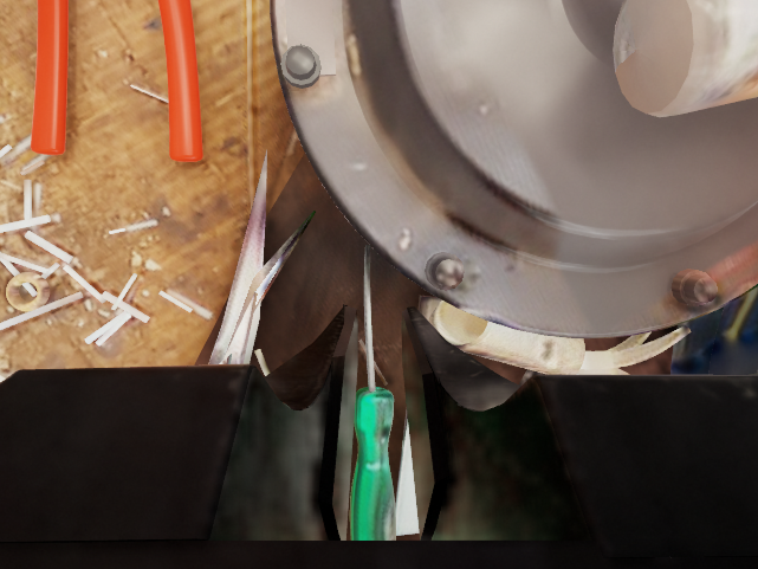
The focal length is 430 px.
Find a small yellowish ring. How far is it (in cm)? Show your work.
Pixel: (20, 302)
Edge pixels: (27, 272), (27, 311)
Span in the image = 311 − 272 = 39 px
True span ≈ 1.4 cm
Distance from the camera = focal length × true span / span in the image = 430 × 1.4 / 39 = 15.4 cm
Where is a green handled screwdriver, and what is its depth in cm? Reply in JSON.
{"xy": [377, 405], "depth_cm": 15.8}
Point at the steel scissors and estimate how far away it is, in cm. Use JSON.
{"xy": [244, 337], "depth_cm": 15.7}
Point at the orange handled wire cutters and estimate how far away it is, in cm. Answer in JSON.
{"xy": [177, 45], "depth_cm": 15.5}
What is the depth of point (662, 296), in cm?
12.6
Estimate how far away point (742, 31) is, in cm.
6.7
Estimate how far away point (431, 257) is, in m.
0.119
